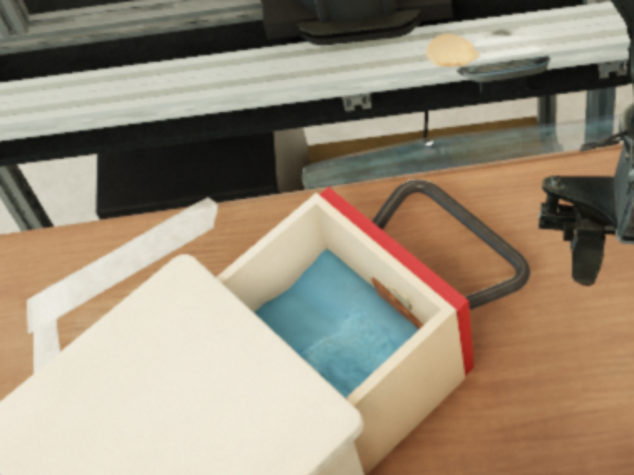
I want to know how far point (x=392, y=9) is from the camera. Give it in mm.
892
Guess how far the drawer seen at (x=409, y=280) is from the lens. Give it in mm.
711
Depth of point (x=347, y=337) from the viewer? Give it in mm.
752
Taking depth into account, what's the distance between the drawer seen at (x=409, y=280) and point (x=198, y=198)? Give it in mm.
434
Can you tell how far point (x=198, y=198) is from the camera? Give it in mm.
1114
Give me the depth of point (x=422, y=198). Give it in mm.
841
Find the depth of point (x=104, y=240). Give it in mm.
861
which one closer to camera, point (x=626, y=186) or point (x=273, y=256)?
point (x=626, y=186)
